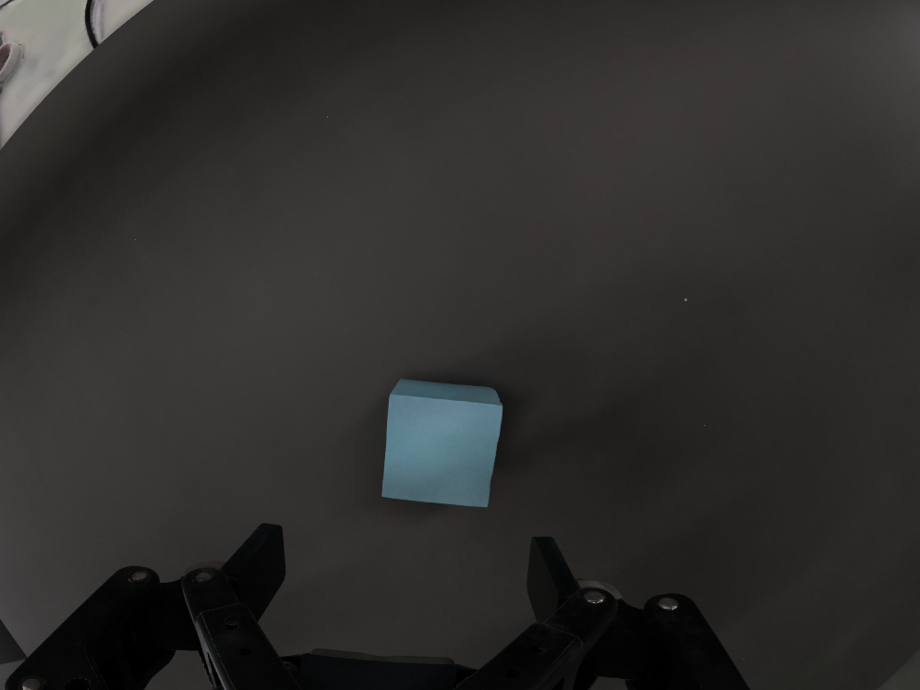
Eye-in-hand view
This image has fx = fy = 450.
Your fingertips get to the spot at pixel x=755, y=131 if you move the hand 0.260 m right, 0.246 m up and 0.130 m forward.
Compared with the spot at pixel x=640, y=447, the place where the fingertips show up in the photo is lower.
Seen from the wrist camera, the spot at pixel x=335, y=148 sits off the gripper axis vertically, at 0.202 m up.
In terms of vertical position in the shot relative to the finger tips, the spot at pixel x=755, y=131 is further up.
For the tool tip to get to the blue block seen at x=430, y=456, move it 0.006 m right, 0.009 m up and 0.086 m forward.
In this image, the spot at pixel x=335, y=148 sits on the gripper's left.
